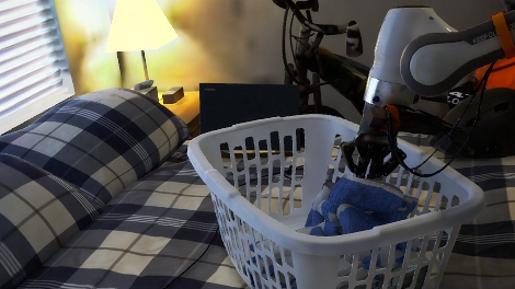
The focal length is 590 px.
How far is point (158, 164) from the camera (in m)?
1.898
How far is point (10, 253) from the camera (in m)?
1.304
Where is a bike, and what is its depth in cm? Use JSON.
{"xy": [346, 73], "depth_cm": 234.1}
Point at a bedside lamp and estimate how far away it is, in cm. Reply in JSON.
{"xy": [147, 24], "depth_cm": 247.9}
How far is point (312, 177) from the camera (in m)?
1.460
